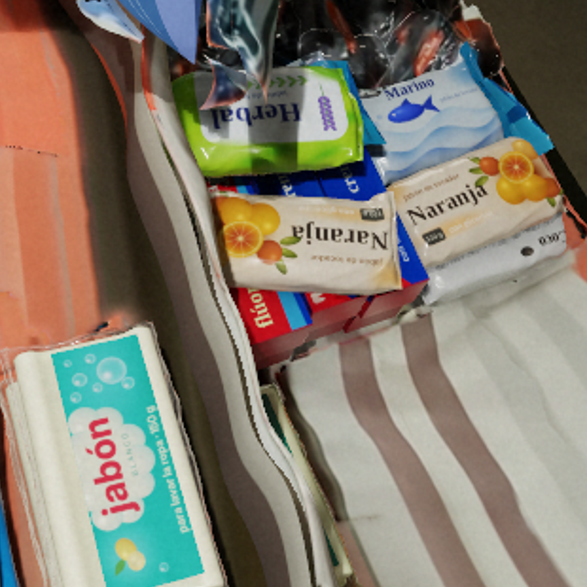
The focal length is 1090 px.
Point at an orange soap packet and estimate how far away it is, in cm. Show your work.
Pixel: (258, 226)
Edges: (304, 196), (304, 291)
Size in pixels = 291 - 196 = 95 px
Physical size: about 5.2 cm
Depth = focal length * physical size / size in pixels = 1090 * 5.2 / 95 = 59.7 cm
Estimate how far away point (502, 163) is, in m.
0.658
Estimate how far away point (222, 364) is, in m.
0.457
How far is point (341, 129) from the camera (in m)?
0.576
